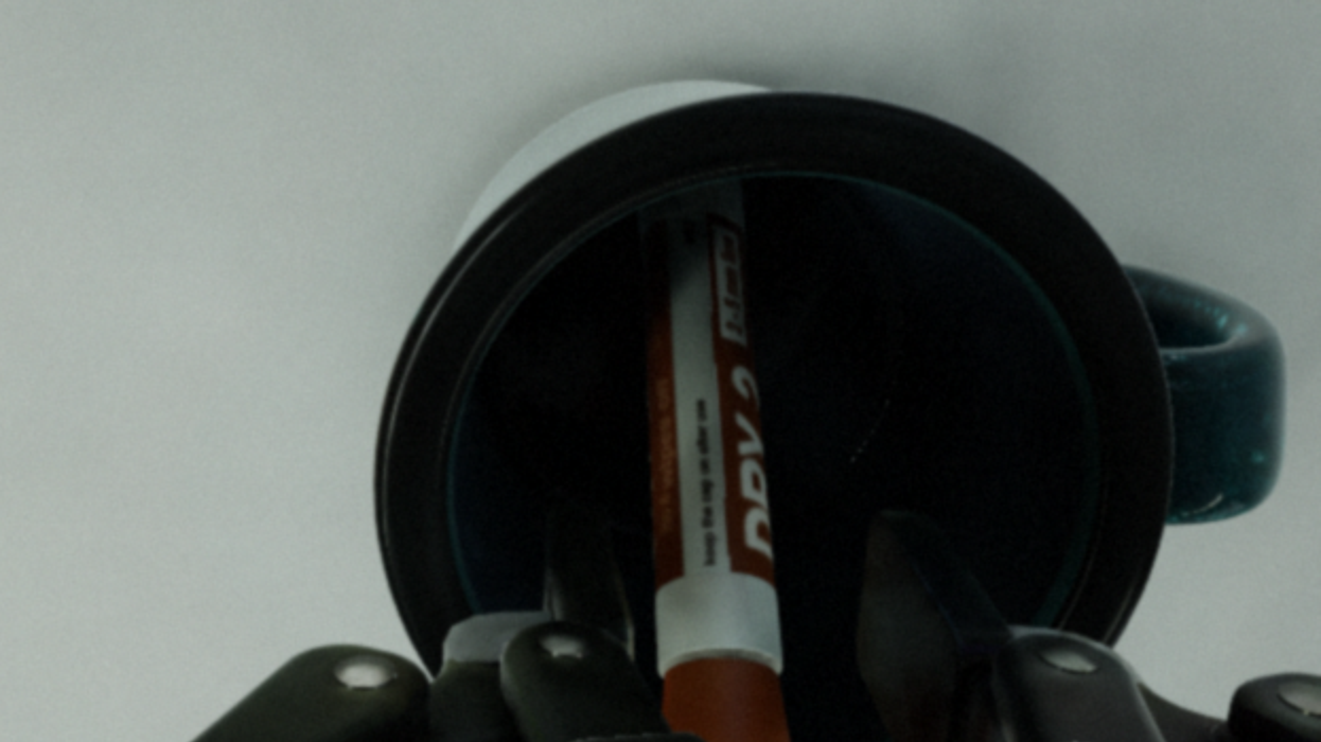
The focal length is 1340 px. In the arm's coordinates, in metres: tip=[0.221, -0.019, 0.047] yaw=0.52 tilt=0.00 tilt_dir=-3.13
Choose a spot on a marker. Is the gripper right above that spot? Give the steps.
Marker: at (690, 518)
Spot straight below the gripper: (713, 533)
Offset right in the image ≈ -0.003 m
Offset up in the image ≈ 0.001 m
Image right, in the arm's axes = (cos(yaw), sin(yaw)) = (cos(0.52), sin(0.52)) = (0.868, 0.497)
Image up, in the arm's axes = (-sin(yaw), cos(yaw)) = (-0.497, 0.868)
Move = offset right × image right + offset up × image up = -0.003 × (0.868, 0.497) + 0.001 × (-0.497, 0.868) = (-0.003, -0.001) m
Target = tip + move = (0.221, -0.019) + (-0.003, -0.001) = (0.218, -0.020) m
Length of the move = √((-0.003)² + (-0.001)²) = 0.003 m
Lined up (within 0.02 m)? 0.003 < 0.02, so yes
